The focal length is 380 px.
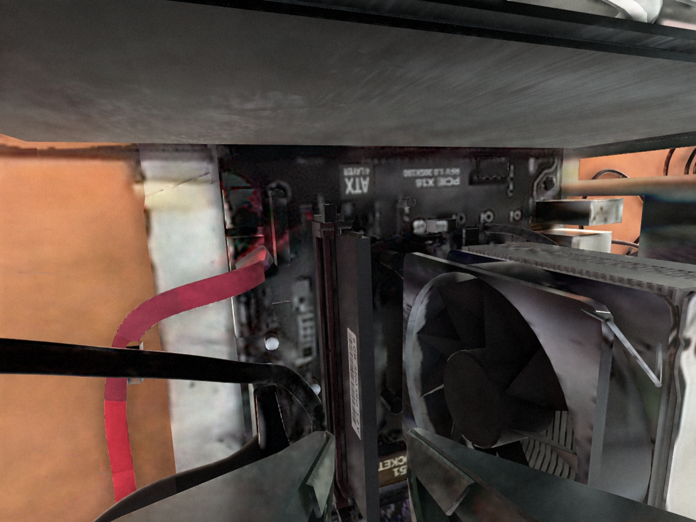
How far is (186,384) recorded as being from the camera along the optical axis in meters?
0.184

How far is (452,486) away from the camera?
0.220 ft

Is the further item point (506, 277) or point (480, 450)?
point (480, 450)

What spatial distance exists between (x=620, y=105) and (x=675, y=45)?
0.037 m

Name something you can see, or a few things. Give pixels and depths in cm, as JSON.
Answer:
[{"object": "red sata cable", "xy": [225, 290], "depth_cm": 13.1}, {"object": "installed ram stick", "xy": [361, 417], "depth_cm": 16.4}]

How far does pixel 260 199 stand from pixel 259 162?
18 mm

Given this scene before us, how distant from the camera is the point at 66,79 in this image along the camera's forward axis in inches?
2.58

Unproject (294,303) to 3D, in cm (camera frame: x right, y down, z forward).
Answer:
(-2.5, 2.0, 18.2)

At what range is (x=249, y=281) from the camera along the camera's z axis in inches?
5.41

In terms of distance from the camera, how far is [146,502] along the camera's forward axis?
0.132 m

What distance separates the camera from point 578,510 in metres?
0.049

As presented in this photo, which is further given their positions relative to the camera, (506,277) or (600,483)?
(506,277)

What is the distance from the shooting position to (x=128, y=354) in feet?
0.337

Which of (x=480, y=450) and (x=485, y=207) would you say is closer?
(x=480, y=450)

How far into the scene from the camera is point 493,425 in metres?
0.119

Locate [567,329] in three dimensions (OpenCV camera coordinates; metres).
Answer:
(0.051, 0.016, 0.089)

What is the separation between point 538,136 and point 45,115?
0.540ft

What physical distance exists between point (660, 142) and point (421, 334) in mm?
143
